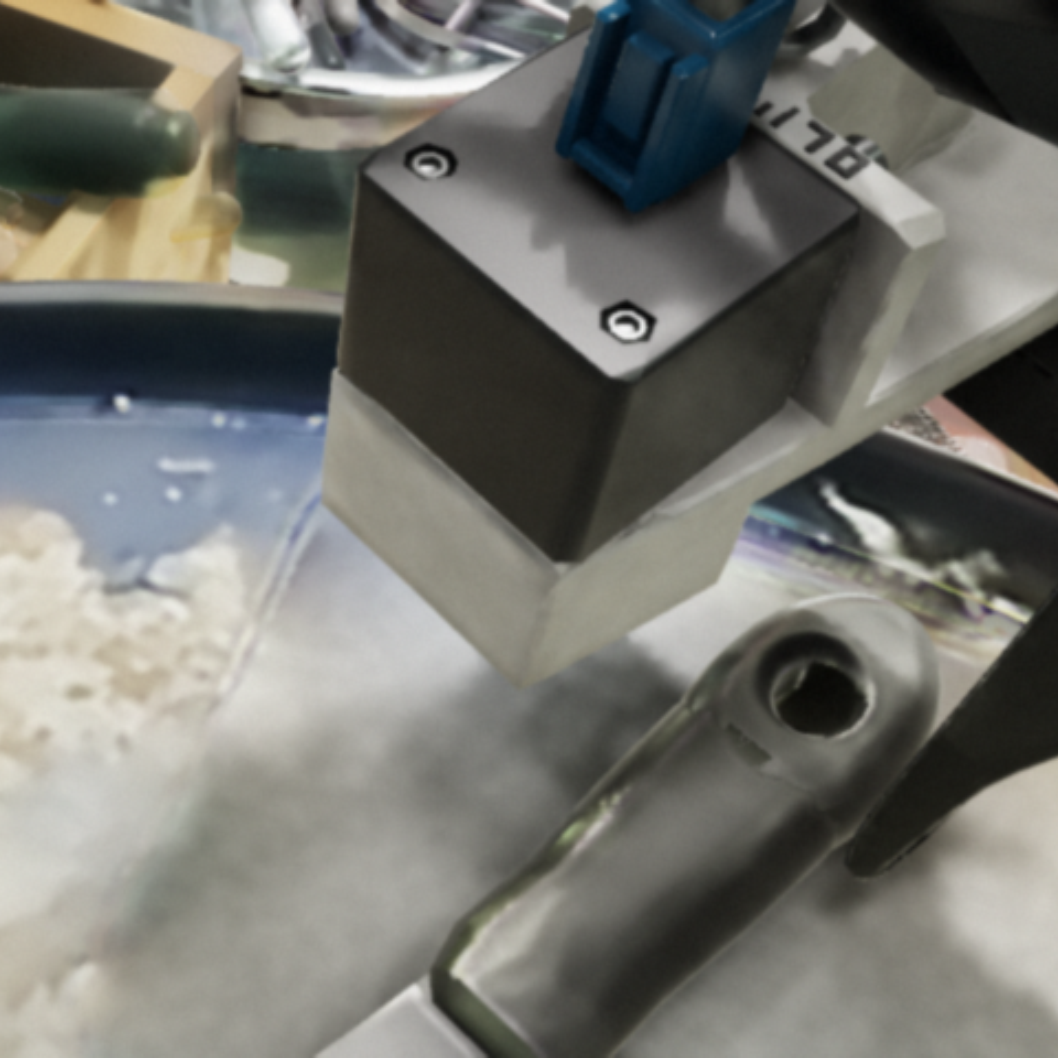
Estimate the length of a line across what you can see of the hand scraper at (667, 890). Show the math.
True span ≈ 2.9 cm
Edges: (580, 802), (724, 948)
Span in pixels = sqrt((724 - 580)^2 + (948 - 802)^2) = 205 px
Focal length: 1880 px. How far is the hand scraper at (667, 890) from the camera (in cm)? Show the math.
Distance from the camera = focal length * true span / span in pixels = 1880 * 2.9 / 205 = 26.6 cm
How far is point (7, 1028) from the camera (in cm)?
27.1
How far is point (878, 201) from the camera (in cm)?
14.8
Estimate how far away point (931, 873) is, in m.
0.29
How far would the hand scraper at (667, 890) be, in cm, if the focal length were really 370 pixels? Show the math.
Distance from the camera = focal length * true span / span in pixels = 370 * 2.9 / 205 = 5.2 cm
